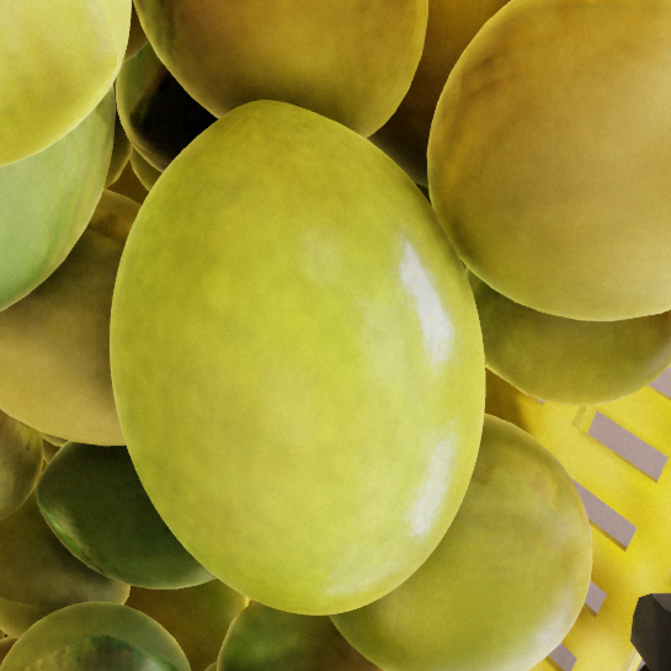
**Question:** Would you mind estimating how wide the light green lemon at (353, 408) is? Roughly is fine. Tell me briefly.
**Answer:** I'd say 2in.

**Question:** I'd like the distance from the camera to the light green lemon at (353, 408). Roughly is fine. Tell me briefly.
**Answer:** 6in or so.

